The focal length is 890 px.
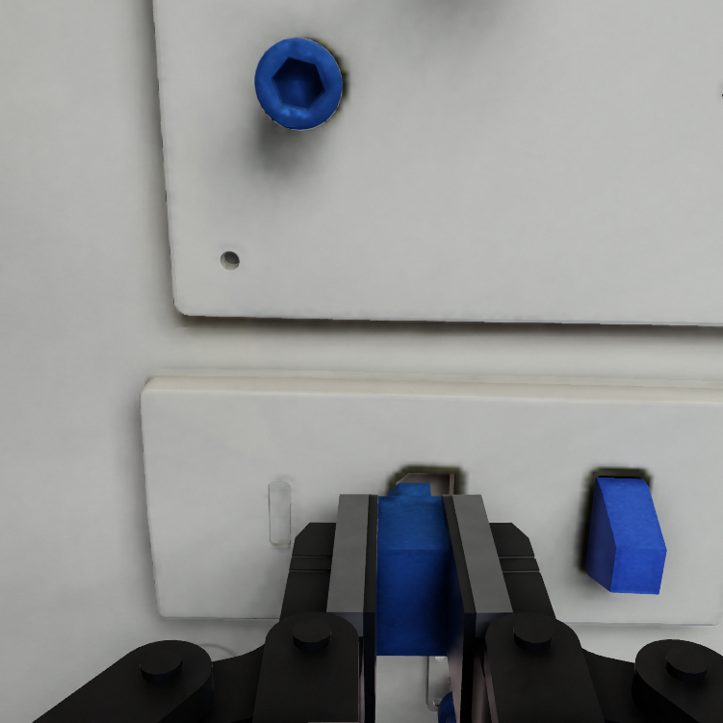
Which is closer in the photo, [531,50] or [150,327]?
[531,50]

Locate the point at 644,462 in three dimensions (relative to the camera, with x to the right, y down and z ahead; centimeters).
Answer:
(5.4, 1.9, 16.9)

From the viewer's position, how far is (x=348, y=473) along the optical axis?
0.171 m

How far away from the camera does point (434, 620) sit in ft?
0.477

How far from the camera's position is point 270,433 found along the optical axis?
168 mm

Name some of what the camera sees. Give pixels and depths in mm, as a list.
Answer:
- small blue fastener (296, 93): 135 mm
- small blue block (641, 550): 156 mm

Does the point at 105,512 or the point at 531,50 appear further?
the point at 105,512

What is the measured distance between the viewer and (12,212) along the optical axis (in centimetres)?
16.4

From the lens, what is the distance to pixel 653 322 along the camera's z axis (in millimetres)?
160

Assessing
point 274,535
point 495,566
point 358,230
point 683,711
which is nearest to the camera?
point 683,711

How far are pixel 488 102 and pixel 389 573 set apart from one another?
0.078 m

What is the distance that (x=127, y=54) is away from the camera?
0.154 metres

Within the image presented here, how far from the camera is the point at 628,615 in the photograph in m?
0.181

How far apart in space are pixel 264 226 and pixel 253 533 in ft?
0.200

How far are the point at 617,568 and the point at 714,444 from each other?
0.104ft

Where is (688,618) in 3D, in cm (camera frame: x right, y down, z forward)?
(6.7, 5.3, 18.1)

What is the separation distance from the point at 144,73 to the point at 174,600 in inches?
3.97

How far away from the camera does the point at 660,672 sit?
0.107 meters
